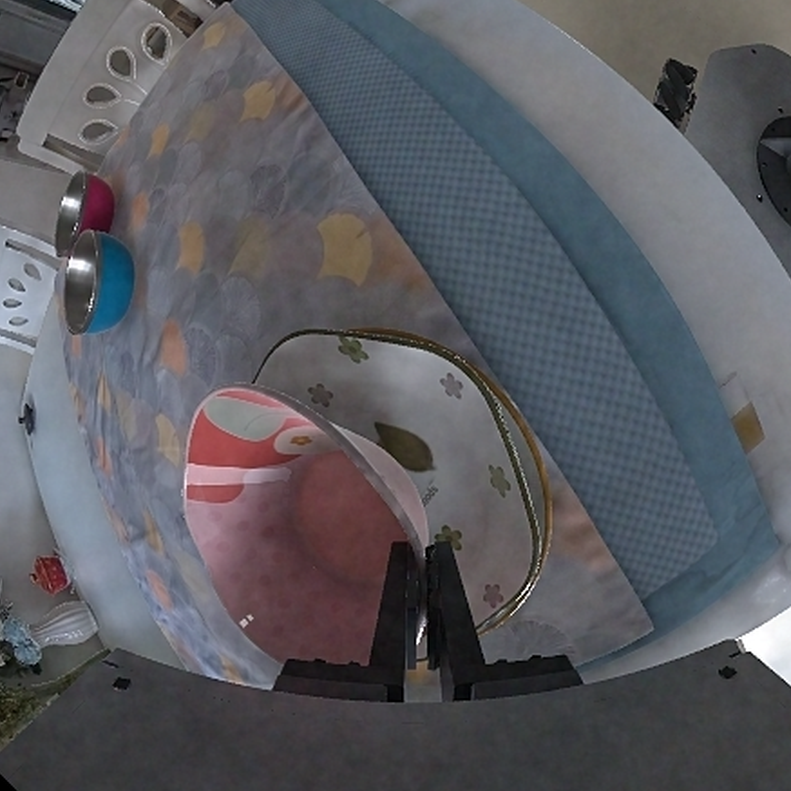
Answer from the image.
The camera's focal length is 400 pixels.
For the blue steel bowl @ (102, 274), what's the left/right correction for the gripper (millimeters)?
left 327
Tell me how much farther the gripper must advance to line up with the blue steel bowl @ (102, 274). Measure in millimeters.
178
